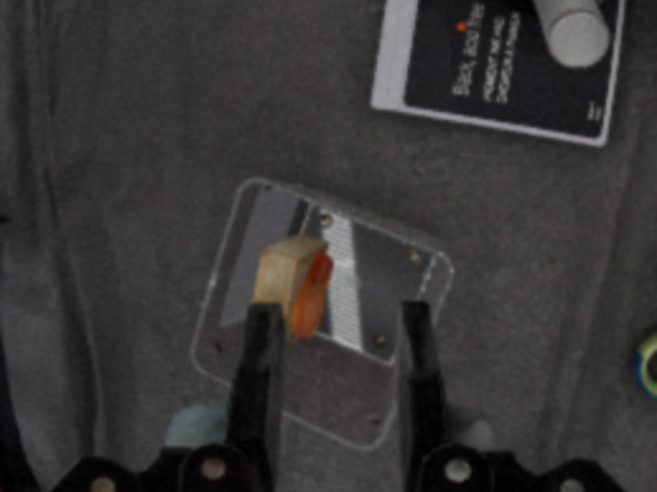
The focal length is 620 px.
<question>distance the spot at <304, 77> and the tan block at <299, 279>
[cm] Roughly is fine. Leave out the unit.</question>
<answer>11</answer>
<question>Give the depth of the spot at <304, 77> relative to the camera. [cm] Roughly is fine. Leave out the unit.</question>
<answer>33</answer>
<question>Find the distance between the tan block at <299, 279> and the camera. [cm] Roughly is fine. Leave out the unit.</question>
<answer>30</answer>
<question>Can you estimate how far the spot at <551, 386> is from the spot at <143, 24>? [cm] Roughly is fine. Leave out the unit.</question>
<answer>32</answer>
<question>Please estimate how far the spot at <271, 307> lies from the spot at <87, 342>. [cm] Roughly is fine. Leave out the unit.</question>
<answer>32</answer>
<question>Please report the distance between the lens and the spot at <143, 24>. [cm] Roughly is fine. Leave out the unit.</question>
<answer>35</answer>
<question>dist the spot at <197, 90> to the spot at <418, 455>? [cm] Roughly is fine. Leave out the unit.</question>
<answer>29</answer>
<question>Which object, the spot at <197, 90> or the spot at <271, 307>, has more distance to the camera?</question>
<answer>spot at <197, 90></answer>
